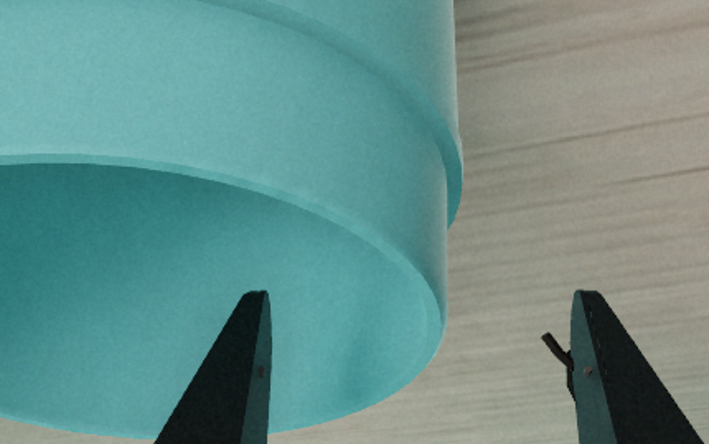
Operator: Between the spot at (403, 119) and the spot at (46, 193), what's closest to the camera?
Robot: the spot at (403, 119)
Operator: Of the spot at (200, 301) and the spot at (48, 101), which sits deeper in the scene?
Robot: the spot at (200, 301)
Operator: How far does the spot at (238, 352) lie from the point of view of this shot?
Robot: 8.2 centimetres
Operator: Next, the distance between the spot at (127, 185) and the spot at (294, 104).
Robot: 5.2 centimetres
Operator: Which lies at the greater depth: the spot at (294, 104) or the spot at (127, 185)?
Robot: the spot at (127, 185)
